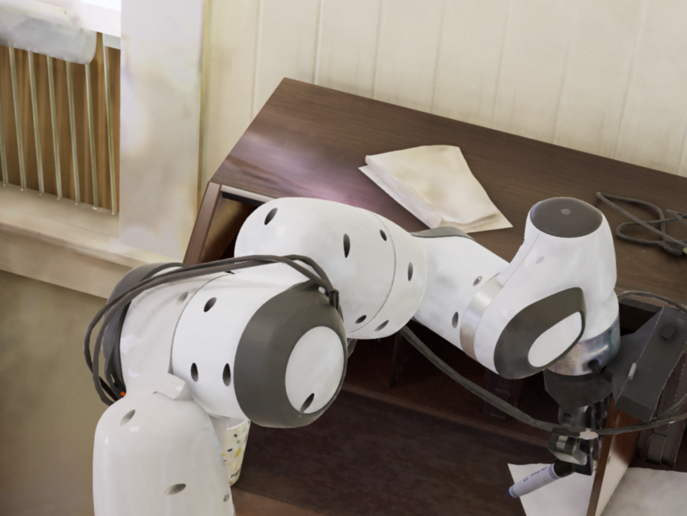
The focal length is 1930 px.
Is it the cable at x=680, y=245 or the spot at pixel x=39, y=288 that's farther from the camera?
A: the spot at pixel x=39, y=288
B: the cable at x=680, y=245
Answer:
A
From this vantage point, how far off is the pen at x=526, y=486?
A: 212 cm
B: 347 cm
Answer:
A
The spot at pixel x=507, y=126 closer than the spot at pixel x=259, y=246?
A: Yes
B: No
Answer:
B
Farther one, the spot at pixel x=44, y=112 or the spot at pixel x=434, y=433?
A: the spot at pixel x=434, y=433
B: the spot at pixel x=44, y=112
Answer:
B
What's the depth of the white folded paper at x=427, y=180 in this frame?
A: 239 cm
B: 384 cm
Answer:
A
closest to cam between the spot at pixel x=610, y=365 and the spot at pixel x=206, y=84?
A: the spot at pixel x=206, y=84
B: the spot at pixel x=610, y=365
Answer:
B
